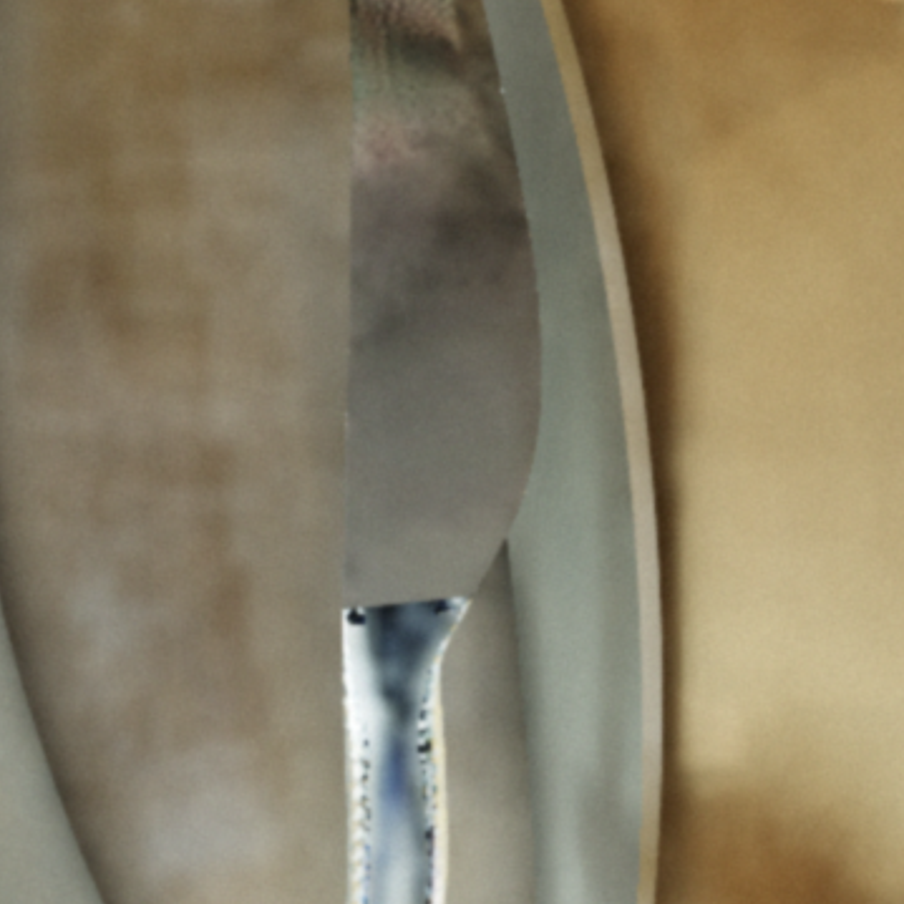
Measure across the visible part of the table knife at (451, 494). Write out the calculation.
Actual size: about 2.0 cm
Endpoints: (345, 494), (523, 495)
Apparent size = sqrt((523 - 345)^2 + (495 - 494)^2) = 178 px
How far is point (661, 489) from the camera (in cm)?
9.8
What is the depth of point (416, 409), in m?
0.071
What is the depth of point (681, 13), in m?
0.062
